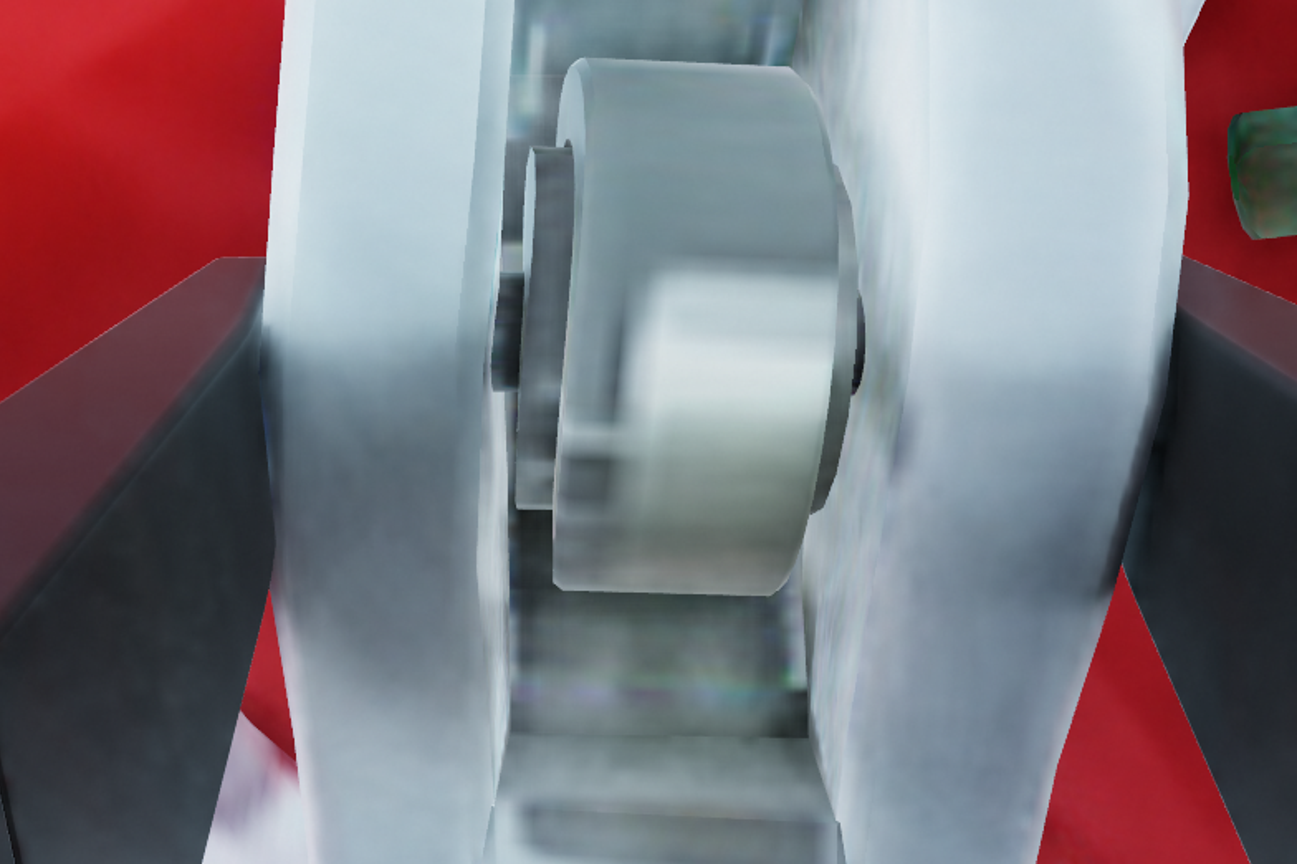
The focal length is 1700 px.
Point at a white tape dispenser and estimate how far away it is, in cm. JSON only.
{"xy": [551, 139], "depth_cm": 12.7}
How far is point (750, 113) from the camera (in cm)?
9.6
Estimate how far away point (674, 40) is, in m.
0.12
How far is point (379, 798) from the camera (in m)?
0.12
